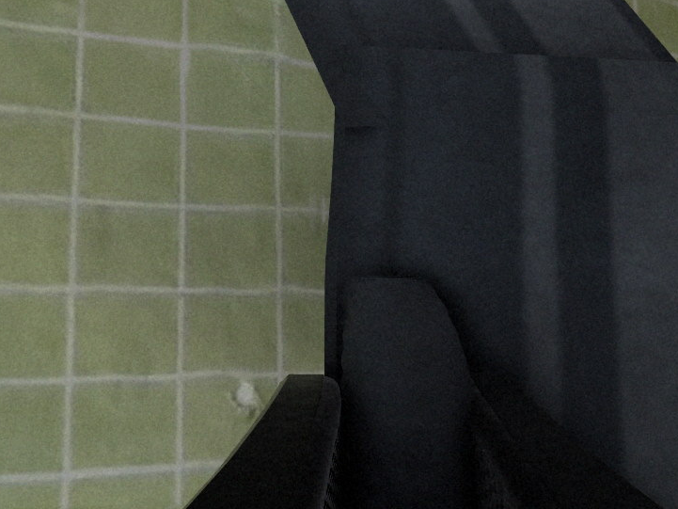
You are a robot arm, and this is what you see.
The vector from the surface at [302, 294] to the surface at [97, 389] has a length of 10 cm.
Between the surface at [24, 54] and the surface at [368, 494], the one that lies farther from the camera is the surface at [24, 54].
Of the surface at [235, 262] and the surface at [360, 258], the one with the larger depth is the surface at [235, 262].
